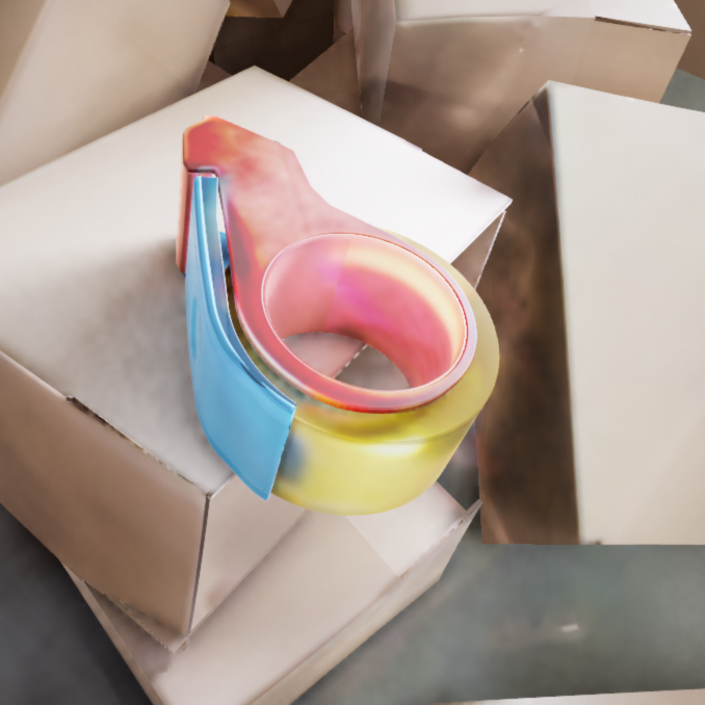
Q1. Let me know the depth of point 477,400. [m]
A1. 0.256 metres.

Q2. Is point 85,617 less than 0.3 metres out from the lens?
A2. No.

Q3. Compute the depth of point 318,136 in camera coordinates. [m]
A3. 0.425 metres.

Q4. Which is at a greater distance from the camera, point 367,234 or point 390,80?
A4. Point 390,80.

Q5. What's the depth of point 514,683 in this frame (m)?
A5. 0.471 metres.

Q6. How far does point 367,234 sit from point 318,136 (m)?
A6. 0.161 metres.

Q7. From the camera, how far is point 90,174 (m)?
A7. 0.369 metres.

